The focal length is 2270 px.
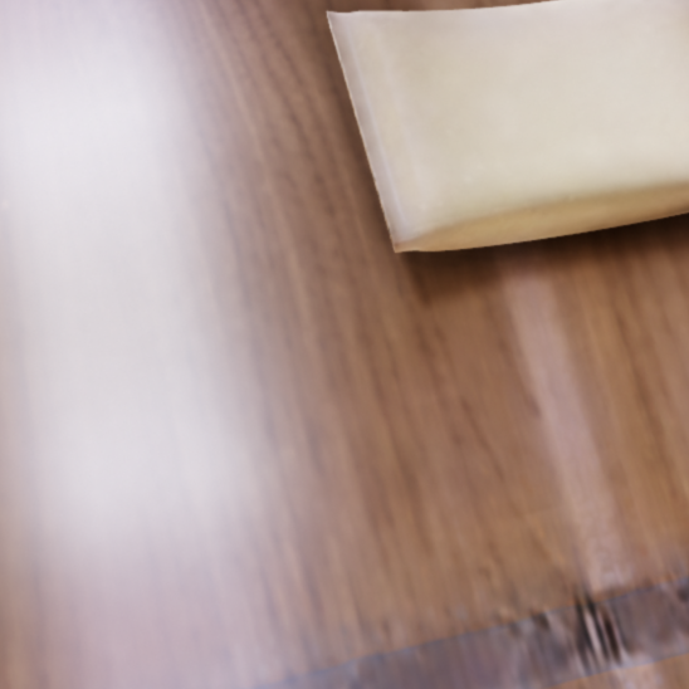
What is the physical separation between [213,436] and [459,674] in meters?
0.094

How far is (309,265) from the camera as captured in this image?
24.59 inches

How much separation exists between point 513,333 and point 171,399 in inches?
3.67

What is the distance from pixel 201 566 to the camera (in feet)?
1.926

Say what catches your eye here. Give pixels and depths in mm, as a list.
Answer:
- small cream-coloured packet (596, 111): 606 mm

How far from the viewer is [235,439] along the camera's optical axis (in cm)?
60.3

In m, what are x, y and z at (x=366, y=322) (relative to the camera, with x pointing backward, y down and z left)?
(-0.615, -0.006, -0.006)

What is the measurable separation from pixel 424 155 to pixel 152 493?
11.5 centimetres

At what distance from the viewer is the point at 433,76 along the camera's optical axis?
61.6cm

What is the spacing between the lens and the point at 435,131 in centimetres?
60.8

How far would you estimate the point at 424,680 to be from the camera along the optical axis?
1.858 feet

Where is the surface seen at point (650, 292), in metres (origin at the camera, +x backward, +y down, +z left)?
(-0.610, -0.014, -0.083)

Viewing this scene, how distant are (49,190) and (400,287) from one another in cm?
10.5

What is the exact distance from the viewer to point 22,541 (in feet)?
1.954

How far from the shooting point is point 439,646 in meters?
0.570
